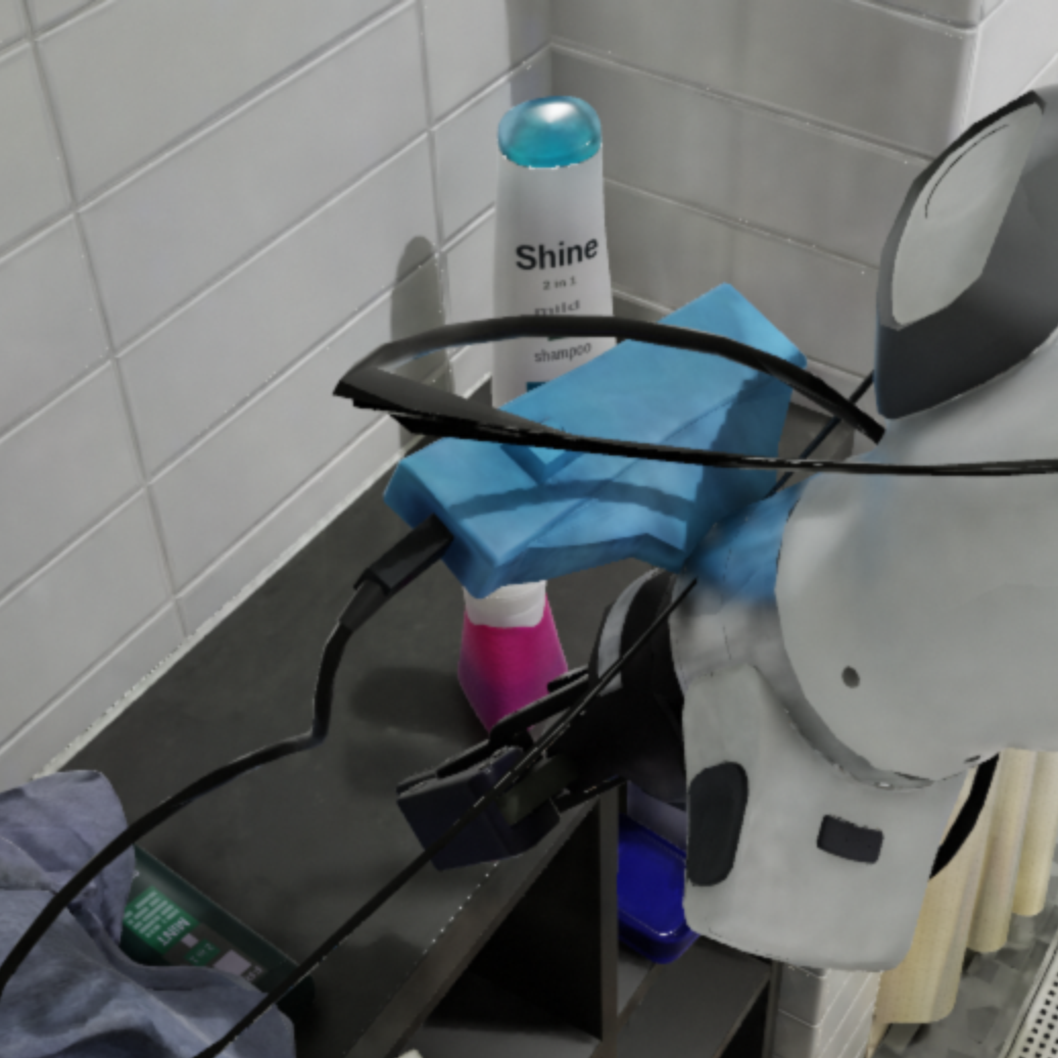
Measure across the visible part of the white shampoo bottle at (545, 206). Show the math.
Physical size ≈ 5.5 cm
Edges: (494, 207), (604, 205)
Size in pixels = √((604 − 494)² + (207 − 205)²) = 110 px
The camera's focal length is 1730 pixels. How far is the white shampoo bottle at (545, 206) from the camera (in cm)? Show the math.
Depth = focal length × physical size / size in pixels = 1730 × 5.5 / 110 = 86.5 cm
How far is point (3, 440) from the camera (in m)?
0.712
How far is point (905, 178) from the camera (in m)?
0.904
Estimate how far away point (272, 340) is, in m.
0.845
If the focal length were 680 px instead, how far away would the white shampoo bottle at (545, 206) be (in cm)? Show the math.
Depth = focal length × physical size / size in pixels = 680 × 5.5 / 110 = 34.0 cm
